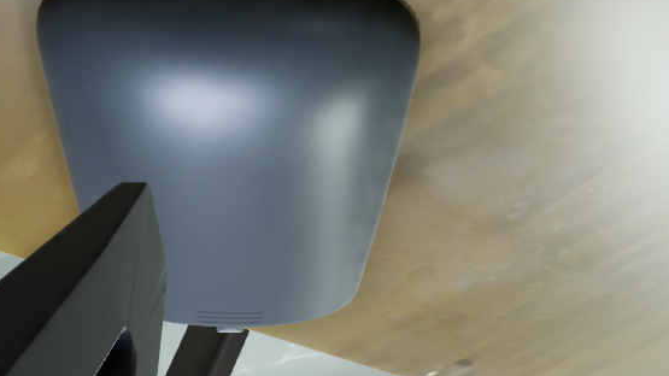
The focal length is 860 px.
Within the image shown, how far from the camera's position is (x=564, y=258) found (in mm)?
174

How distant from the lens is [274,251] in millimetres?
142

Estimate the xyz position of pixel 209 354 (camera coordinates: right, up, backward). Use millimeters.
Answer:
(-84, -112, -581)

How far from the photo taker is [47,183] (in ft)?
0.484

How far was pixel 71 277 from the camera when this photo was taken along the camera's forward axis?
65 mm

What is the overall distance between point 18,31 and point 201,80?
0.029 m

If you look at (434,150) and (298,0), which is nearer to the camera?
(298,0)

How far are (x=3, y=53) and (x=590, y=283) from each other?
124mm

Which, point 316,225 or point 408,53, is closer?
point 408,53

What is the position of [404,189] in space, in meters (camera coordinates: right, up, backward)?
(0.012, 0.000, -0.152)

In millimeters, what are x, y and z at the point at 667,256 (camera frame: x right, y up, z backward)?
(68, -14, -174)

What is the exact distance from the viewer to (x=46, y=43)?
114 millimetres

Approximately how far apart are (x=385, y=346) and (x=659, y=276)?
0.064 m

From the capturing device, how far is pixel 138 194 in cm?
8.2

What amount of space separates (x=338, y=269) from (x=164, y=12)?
6.3cm

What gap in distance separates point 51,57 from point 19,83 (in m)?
0.016

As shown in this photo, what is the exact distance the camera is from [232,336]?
0.584m

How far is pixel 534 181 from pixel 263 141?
0.184 feet

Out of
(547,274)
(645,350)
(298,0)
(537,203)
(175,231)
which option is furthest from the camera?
(645,350)

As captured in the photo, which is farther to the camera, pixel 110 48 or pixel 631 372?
pixel 631 372

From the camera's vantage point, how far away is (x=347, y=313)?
0.190m

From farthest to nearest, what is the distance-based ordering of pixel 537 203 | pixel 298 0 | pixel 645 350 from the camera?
pixel 645 350
pixel 537 203
pixel 298 0

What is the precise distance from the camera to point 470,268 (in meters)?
0.176
